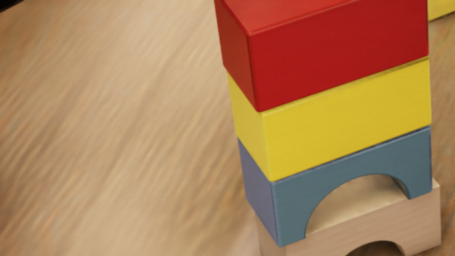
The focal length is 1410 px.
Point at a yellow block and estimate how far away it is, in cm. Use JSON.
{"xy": [390, 97], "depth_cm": 46.2}
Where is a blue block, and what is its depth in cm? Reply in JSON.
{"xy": [286, 194], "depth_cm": 46.7}
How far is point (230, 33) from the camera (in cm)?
44.2
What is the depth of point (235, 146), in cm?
57.3
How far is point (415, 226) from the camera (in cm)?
50.5
